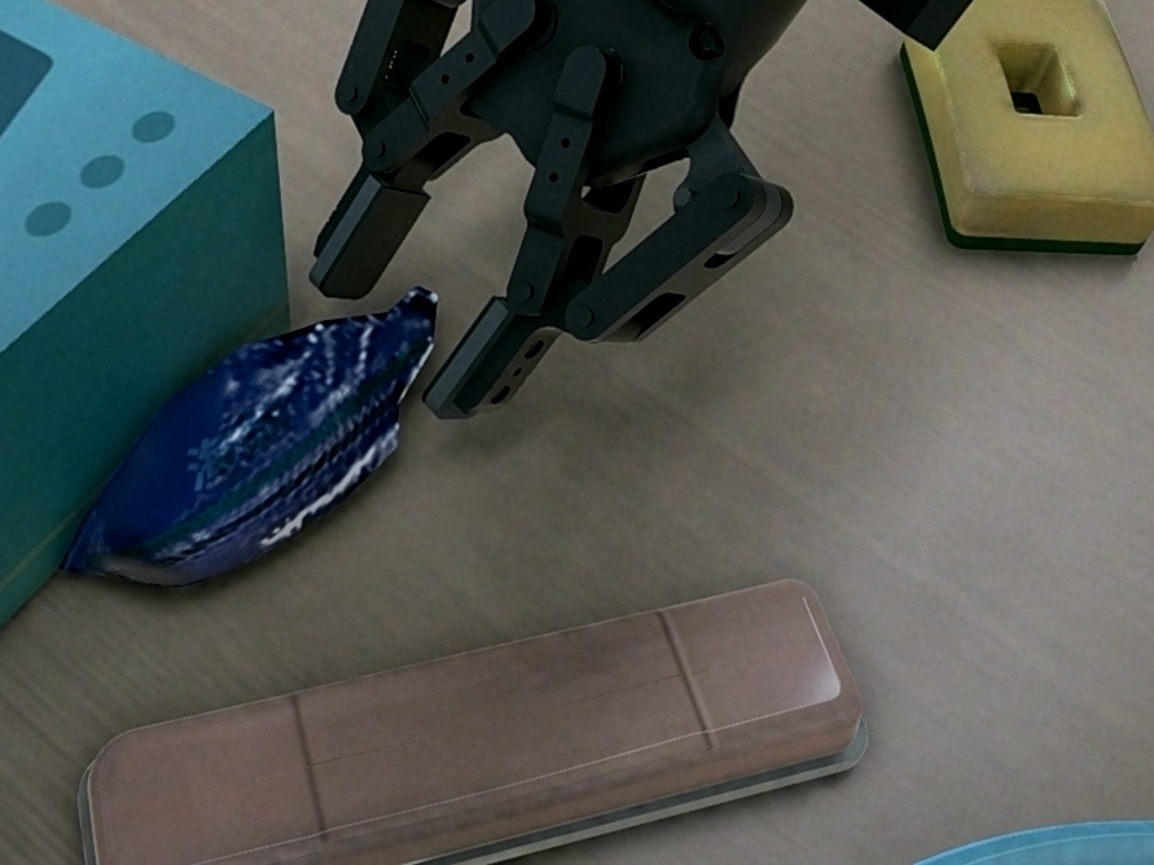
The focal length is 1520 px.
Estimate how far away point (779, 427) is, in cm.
44.8
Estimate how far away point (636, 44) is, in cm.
37.3
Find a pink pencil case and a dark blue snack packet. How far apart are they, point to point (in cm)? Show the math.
Pink pencil case: at (600, 702), depth ≈ 36.3 cm
Dark blue snack packet: at (192, 490), depth ≈ 38.3 cm
Offset in the image plane ≈ 11.3 cm
Depth offset = 38.3 - 36.3 = 2.0 cm
Distance = √(offset in the image plane² + depth offset²) = √(11.3² + 2.0²) = 11.5 cm
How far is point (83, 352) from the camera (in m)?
0.364
